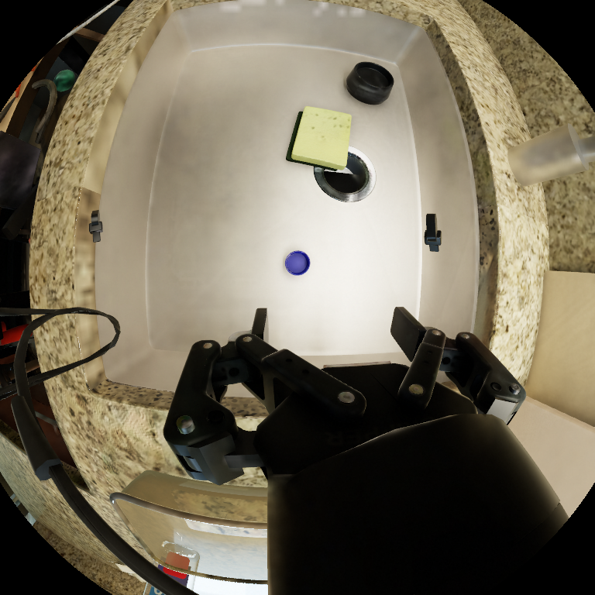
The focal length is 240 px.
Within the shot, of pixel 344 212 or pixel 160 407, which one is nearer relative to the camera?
pixel 160 407

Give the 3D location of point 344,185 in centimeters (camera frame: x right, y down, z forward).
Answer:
(6.7, -16.0, 31.5)

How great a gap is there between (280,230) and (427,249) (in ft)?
0.66

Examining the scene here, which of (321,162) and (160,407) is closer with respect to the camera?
(160,407)

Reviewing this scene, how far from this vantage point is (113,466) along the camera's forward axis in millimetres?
163

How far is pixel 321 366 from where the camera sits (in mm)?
278

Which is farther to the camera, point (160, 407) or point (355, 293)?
point (355, 293)

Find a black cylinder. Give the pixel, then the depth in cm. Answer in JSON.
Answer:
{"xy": [369, 87], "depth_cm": 24.1}

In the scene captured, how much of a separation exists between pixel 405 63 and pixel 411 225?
31.4 cm

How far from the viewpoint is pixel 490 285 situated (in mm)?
187

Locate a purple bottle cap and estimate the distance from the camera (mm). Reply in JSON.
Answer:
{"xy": [295, 263], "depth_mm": 295}

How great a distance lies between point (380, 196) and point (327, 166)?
0.272 feet

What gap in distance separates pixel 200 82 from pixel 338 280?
38.5cm

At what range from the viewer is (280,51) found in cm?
25.5

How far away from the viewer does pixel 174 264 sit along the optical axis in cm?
28.4

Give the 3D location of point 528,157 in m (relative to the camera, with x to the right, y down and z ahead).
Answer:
(0.235, -0.142, 0.133)

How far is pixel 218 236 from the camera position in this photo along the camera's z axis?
285 millimetres

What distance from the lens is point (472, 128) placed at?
0.564ft

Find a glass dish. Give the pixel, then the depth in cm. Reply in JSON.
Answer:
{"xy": [182, 500], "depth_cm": 13.5}

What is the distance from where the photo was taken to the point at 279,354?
0.09 m

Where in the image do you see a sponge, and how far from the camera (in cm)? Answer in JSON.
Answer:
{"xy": [318, 132], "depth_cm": 25.9}
